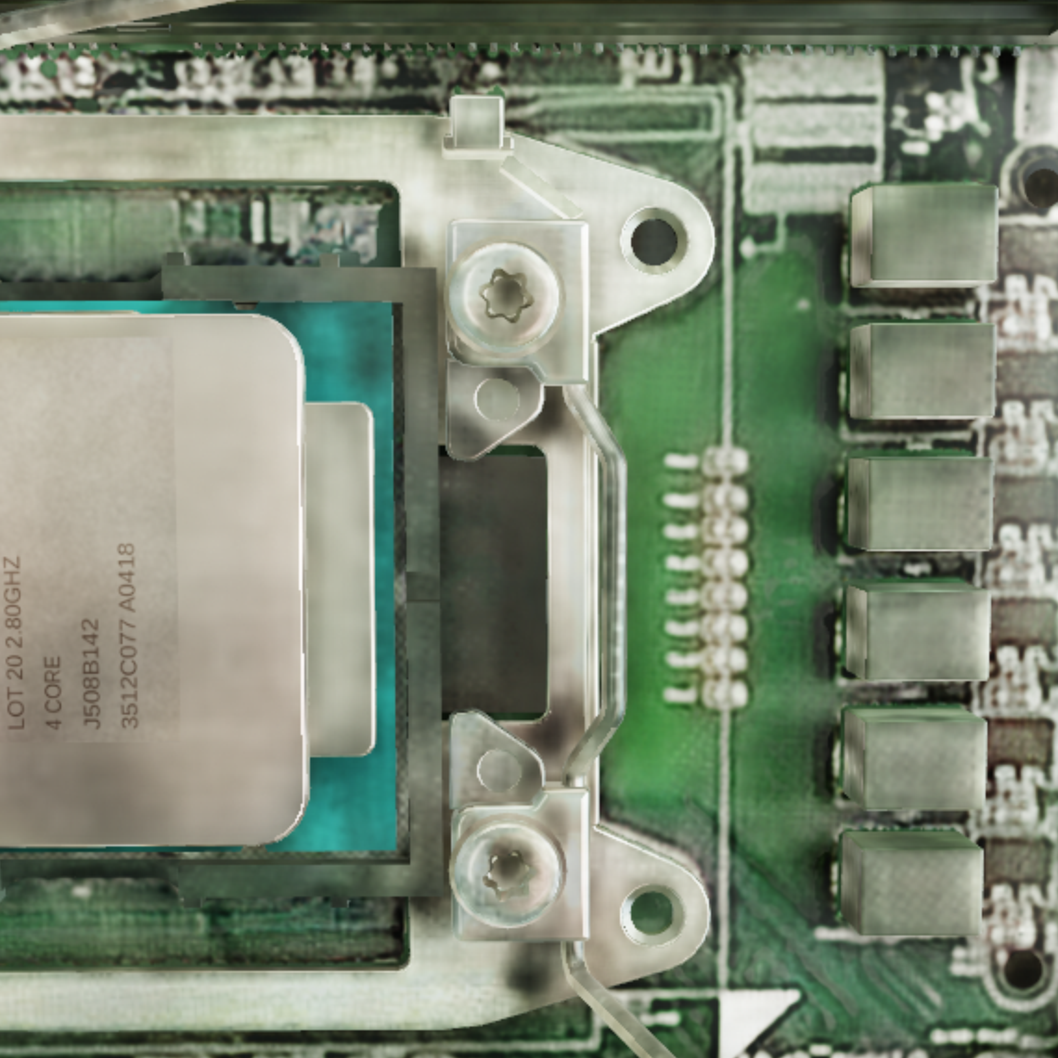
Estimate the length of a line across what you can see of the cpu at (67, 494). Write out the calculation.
Actual span ≈ 4.4 cm
Endpoints: (66, 300), (70, 851)
Span in the image = √((70 − 66)² + (851 − 300)²) = 551 px
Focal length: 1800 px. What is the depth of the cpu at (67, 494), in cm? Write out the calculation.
Depth = focal length × actual span ÷ span in the image = 1800 × 4.4 ÷ 551 = 14.4 cm
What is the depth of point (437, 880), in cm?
14.9
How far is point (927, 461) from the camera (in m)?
0.144
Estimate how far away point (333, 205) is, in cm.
14.8
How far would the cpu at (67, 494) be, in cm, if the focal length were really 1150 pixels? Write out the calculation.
Depth = focal length × actual span ÷ span in the image = 1150 × 4.4 ÷ 551 = 9.2 cm
